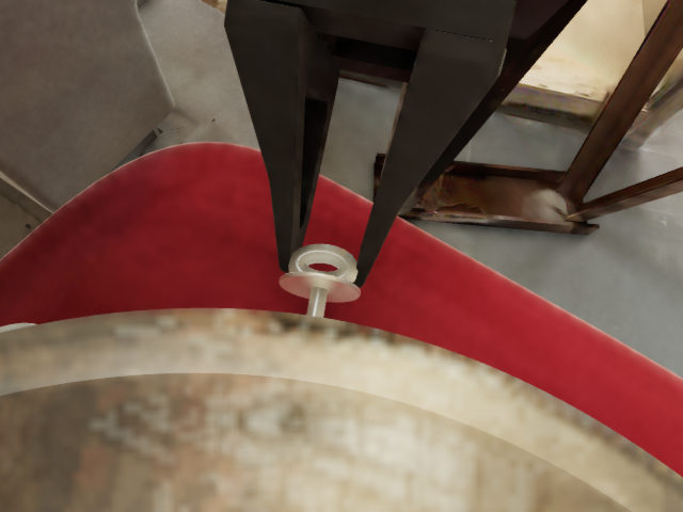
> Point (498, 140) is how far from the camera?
79.2 cm.
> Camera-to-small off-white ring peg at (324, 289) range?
13.0 cm.
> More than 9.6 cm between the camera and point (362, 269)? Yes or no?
Yes.
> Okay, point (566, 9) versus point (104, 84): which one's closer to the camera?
Point (566, 9).
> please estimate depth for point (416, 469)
7.3 cm.
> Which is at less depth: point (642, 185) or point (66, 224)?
Point (66, 224).
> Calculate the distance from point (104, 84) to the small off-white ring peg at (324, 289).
31.8 cm.
